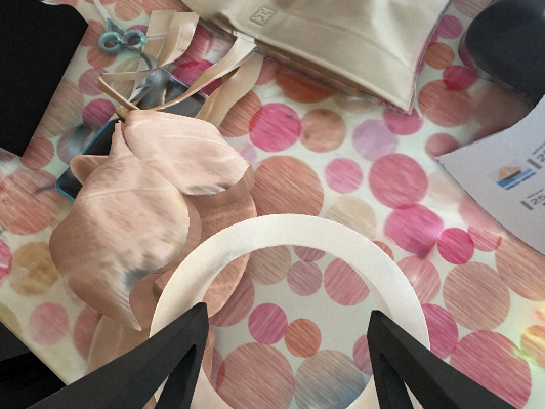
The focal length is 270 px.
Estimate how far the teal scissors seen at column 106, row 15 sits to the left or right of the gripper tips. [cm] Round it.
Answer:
Probably 22 centimetres left.
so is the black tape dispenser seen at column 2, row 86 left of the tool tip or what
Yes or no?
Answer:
yes
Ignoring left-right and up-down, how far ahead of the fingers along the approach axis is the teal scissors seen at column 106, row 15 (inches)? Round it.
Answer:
Around 12 inches forward.
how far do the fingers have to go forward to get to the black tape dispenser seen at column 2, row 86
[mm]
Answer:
192 millimetres more.
